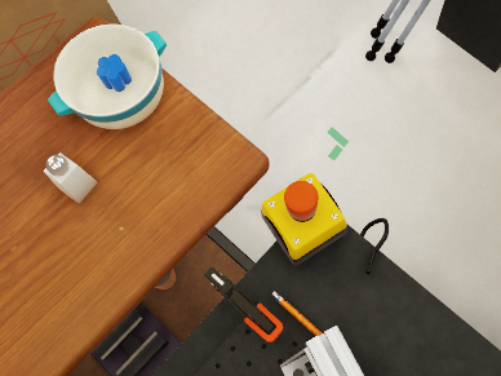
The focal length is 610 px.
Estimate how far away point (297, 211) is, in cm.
67.5
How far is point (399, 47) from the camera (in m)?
1.638
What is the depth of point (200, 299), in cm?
138.0
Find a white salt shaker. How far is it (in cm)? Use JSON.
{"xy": [61, 166], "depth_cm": 70.7}
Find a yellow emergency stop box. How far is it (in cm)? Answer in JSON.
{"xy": [316, 226], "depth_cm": 71.5}
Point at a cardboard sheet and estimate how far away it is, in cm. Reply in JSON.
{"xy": [0, 0], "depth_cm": 74.2}
